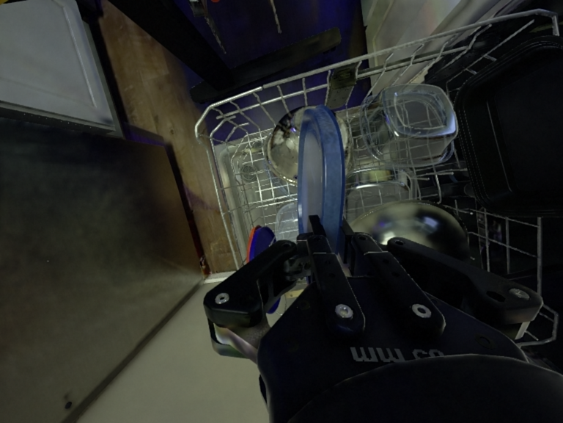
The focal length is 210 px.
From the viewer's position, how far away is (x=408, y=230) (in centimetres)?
36.0

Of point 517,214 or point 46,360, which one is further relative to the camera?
point 46,360

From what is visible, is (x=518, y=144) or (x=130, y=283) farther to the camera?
(x=130, y=283)

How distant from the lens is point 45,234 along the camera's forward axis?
0.520m

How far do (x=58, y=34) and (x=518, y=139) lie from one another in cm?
146.4

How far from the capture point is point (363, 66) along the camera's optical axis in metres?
0.922

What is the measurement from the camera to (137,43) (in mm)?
1029

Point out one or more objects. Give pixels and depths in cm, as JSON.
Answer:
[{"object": "blue kitchenware", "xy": [326, 178], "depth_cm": 13.8}, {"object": "clear container", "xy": [399, 125], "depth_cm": 36.9}]

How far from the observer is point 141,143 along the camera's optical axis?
2.921 ft

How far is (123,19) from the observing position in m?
1.016

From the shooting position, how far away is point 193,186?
113.5 cm

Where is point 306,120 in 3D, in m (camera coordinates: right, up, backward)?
(0.027, 0.101, -0.233)

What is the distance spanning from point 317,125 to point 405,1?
64.8cm

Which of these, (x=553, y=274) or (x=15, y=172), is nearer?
(x=15, y=172)

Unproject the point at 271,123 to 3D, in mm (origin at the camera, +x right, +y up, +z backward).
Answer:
(-48, 424, -1019)

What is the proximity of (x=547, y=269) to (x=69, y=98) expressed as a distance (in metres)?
1.490

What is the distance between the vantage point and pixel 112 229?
68.9 centimetres

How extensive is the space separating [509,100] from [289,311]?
49.7 centimetres
